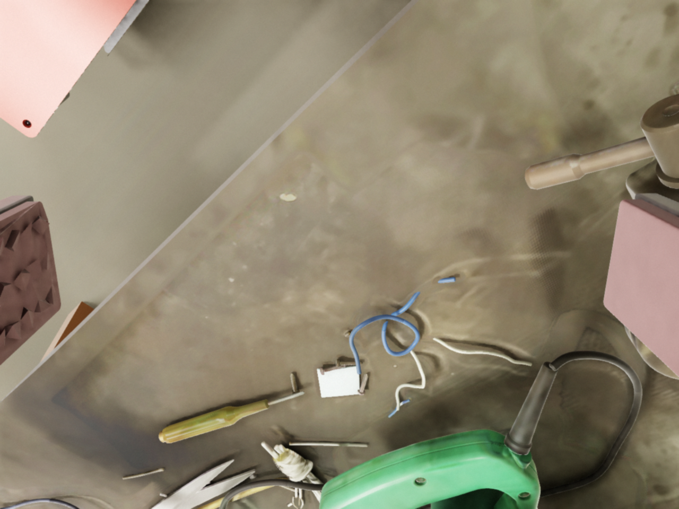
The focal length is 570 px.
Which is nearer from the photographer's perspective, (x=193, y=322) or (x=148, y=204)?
(x=193, y=322)

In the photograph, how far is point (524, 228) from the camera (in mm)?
382

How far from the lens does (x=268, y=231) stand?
0.378 meters

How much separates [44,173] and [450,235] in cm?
106.1

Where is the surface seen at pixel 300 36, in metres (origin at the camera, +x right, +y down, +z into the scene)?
(-0.070, -0.394, 1.028)

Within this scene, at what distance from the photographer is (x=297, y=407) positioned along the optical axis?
49.3 cm

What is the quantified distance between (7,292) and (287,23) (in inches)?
40.29

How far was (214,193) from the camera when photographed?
0.375 metres

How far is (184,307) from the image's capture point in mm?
415

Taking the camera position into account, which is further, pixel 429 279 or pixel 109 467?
pixel 109 467

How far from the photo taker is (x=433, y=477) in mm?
406

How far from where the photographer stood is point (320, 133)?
339mm

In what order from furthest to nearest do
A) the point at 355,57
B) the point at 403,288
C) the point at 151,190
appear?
the point at 151,190 > the point at 403,288 > the point at 355,57

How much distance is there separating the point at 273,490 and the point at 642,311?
0.537 m

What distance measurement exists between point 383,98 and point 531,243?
149 millimetres

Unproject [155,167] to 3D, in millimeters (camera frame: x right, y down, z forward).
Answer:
(-381, -179, 1176)

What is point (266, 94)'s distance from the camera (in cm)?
108.9
